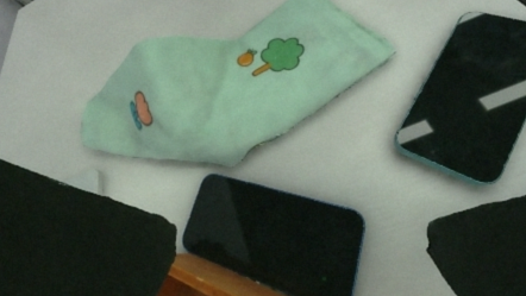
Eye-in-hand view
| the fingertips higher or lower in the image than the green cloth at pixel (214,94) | Lower. |
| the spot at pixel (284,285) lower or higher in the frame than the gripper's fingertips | Lower. |
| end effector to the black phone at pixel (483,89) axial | 11.8 centimeters. |
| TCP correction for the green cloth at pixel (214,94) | Left by 7.3 centimeters, up by 3.0 centimeters. |
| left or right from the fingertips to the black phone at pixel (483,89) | Right. |
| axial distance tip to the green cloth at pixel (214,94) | 19.0 centimeters. |
